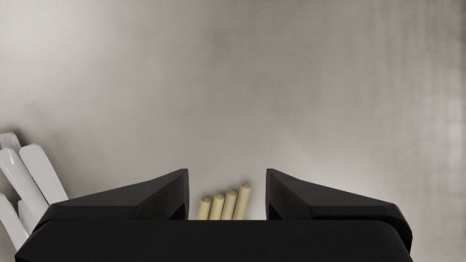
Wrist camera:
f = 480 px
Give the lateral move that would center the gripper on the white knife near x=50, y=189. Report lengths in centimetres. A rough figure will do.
left: 9 cm
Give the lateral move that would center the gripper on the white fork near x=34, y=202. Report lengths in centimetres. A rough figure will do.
left: 10 cm
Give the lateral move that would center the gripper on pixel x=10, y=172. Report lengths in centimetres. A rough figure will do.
left: 11 cm
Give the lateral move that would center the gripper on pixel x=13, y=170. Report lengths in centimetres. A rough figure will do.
left: 11 cm
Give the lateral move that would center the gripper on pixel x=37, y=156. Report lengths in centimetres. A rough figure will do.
left: 9 cm
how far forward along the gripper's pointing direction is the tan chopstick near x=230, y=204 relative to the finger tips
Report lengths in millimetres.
65 mm
